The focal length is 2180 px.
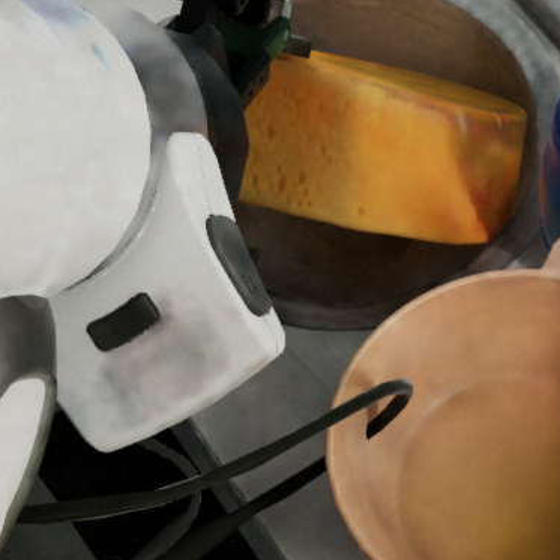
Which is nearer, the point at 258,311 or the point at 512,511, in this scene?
the point at 258,311

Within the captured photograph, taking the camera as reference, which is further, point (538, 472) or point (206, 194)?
point (538, 472)

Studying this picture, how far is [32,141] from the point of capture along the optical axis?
1.689 feet

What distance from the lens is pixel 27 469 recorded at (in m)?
0.567

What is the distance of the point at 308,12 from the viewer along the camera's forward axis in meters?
0.882

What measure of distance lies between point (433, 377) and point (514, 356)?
2.9 cm

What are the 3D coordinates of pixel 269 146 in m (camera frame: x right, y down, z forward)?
(-0.004, -0.049, 0.801)

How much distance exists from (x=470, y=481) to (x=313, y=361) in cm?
9.3

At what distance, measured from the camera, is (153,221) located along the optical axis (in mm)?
598

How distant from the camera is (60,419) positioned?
128.2 cm

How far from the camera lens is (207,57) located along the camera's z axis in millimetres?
679

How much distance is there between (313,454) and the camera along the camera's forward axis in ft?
2.572

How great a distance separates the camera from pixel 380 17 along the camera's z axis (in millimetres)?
883

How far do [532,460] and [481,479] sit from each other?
0.018 m

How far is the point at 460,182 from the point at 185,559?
0.569 ft

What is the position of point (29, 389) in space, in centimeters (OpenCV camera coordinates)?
(-6.3, 2.7, 54.7)

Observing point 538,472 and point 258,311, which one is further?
point 538,472
